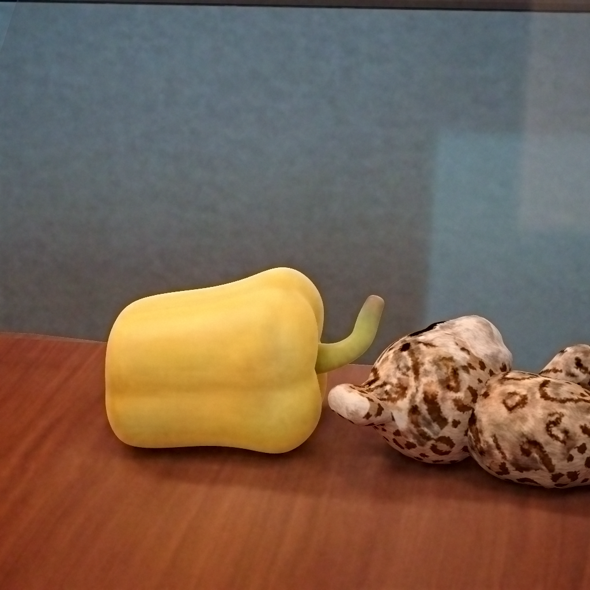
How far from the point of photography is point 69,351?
485 mm

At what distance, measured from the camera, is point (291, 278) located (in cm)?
41.9

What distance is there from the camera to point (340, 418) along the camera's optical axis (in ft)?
1.445

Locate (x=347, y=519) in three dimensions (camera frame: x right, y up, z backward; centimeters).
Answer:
(1.3, -5.5, -39.1)

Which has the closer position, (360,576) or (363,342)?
(360,576)

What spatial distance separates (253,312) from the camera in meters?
0.405

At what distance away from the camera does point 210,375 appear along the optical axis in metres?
0.406

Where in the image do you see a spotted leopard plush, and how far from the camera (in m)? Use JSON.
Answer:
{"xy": [518, 430], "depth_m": 0.391}

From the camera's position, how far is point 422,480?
408mm

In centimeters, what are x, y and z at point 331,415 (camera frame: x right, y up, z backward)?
(1.0, -3.3, -44.3)

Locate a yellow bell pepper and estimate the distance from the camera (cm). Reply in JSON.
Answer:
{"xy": [269, 365], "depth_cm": 39.9}

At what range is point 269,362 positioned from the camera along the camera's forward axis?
39.9cm

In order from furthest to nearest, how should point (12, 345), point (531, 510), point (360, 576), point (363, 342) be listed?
point (12, 345) > point (363, 342) > point (531, 510) > point (360, 576)

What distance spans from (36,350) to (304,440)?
4.30 inches

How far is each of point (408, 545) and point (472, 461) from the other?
4.4 cm

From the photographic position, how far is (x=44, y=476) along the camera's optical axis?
0.415 meters

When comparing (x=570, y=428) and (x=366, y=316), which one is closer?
(x=570, y=428)

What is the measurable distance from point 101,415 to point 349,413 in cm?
8.3

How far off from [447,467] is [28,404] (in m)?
0.122
